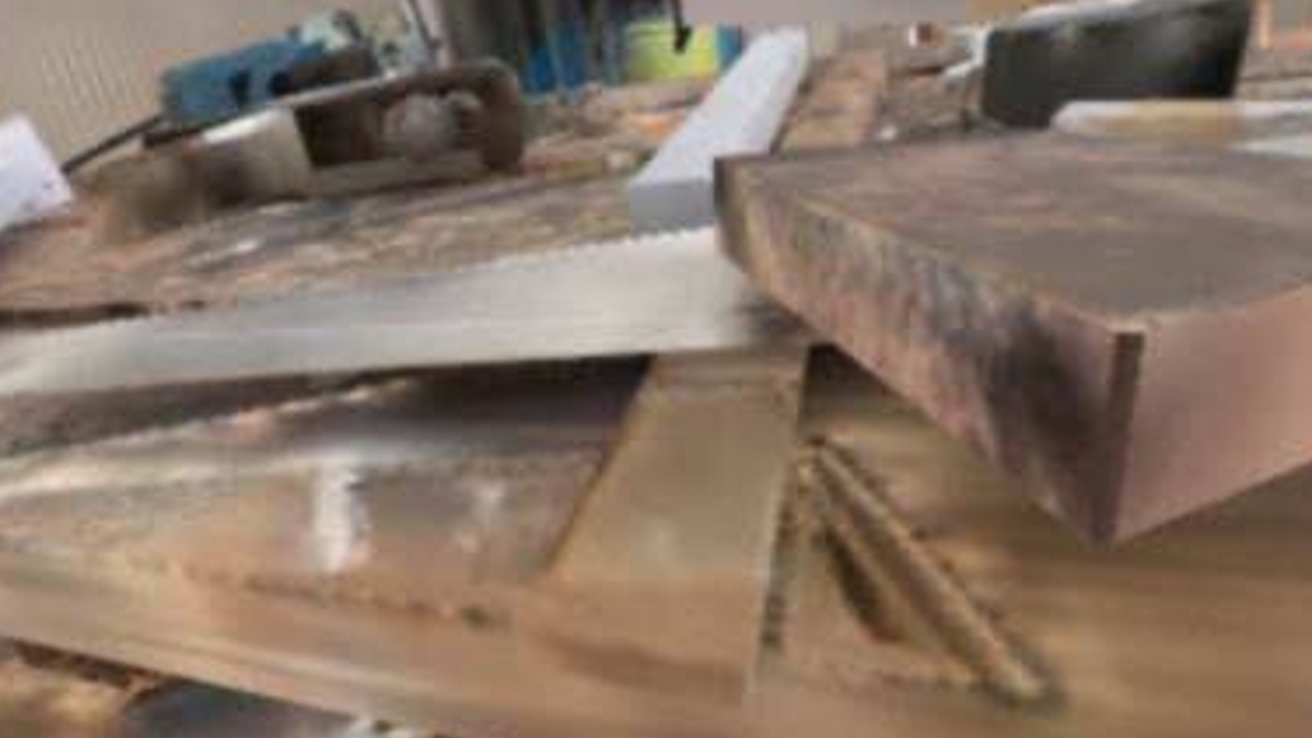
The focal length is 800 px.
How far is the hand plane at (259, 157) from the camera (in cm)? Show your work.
True span ≈ 25.8 cm
Edge pixels: (74, 193), (524, 107)
Span in the image = √((524 − 74)² + (193 − 107)²) = 458 px
Distance = focal length × true span ÷ span in the image = 800 × 25.8 ÷ 458 = 45.1 cm
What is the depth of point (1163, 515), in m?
0.08
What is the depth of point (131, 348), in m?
0.20
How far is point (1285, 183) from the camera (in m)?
0.12
